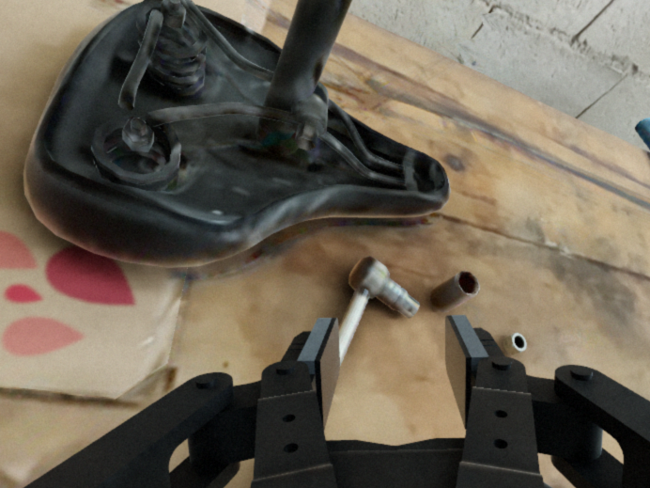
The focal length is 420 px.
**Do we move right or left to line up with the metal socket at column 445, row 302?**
right

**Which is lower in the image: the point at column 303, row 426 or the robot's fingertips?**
the point at column 303, row 426

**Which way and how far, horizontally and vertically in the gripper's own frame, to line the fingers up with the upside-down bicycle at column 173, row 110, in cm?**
left: 11.2cm, up: 9.2cm

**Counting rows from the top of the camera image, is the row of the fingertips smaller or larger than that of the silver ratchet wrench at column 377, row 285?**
larger

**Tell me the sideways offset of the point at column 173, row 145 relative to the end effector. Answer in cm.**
left: 11.4cm

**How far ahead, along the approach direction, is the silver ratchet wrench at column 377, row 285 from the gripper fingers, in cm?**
13.9cm

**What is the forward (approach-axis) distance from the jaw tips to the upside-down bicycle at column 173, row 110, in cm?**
8.3cm

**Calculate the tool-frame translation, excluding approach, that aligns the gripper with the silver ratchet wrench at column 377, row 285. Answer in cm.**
left: 0.9cm, down: 1.8cm

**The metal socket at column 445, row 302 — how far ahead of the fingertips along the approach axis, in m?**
0.167m

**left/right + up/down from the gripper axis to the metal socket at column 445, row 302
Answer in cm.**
right: 4.3cm, down: 3.9cm

